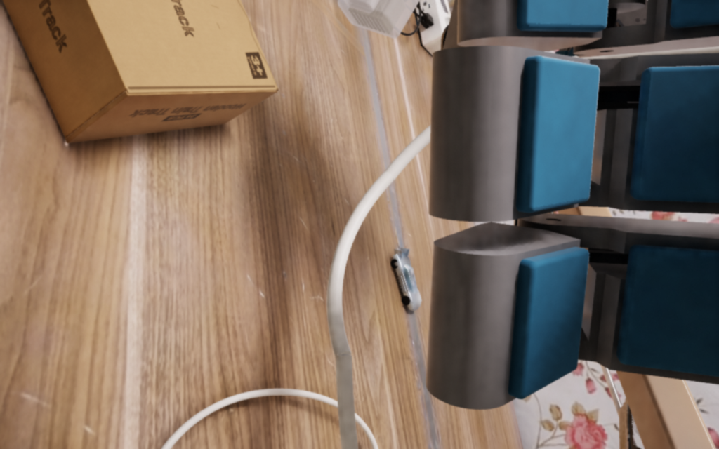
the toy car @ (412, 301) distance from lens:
59.4 centimeters
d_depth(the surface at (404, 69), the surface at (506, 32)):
73.8 centimeters
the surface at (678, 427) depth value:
15.9 centimeters
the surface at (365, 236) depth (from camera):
57.8 centimeters
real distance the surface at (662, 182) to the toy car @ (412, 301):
51.6 centimeters
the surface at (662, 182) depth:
8.7 centimeters
